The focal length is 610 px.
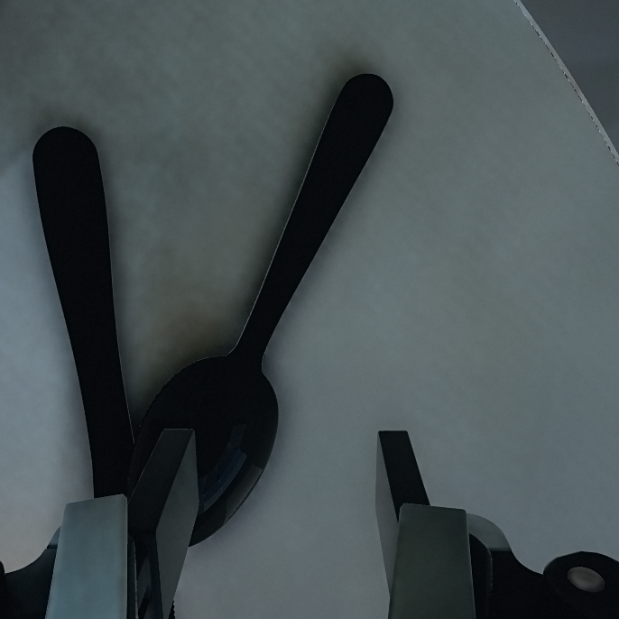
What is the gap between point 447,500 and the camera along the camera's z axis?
0.191 metres

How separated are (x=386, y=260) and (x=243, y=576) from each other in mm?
107

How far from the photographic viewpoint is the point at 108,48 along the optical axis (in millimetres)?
196

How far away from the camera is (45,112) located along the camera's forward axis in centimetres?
19.1

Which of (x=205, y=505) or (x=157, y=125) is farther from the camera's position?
(x=157, y=125)

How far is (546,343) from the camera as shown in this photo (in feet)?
0.657

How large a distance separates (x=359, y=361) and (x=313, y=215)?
0.048 meters

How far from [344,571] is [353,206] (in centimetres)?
11.4

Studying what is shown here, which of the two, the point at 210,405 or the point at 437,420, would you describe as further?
the point at 437,420

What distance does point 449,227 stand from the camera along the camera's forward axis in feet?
0.660

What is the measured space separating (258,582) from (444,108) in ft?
0.536

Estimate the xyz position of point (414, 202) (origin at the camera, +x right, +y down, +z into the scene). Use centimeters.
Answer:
(3.5, -3.5, 20.1)

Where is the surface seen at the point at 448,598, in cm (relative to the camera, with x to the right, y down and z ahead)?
(1.7, 3.6, 7.7)

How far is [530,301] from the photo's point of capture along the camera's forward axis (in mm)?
201

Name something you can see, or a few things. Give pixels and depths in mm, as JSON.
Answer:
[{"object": "black plastic knife", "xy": [64, 153], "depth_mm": 186}, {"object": "black plastic spoon", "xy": [229, 423], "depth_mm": 168}]

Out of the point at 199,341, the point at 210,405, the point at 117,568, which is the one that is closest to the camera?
the point at 117,568

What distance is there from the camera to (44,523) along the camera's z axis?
178 millimetres

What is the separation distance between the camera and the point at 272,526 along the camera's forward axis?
18.5 cm
